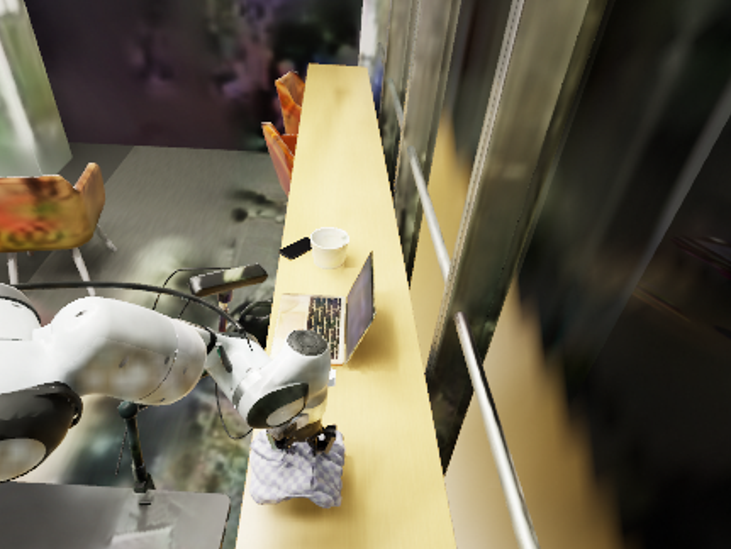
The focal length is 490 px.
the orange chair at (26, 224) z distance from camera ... 7 ft.
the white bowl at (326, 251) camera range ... 6 ft.
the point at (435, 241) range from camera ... 5 ft.
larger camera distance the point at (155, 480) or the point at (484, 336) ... The point at (155, 480).
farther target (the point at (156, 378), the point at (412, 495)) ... The point at (412, 495).
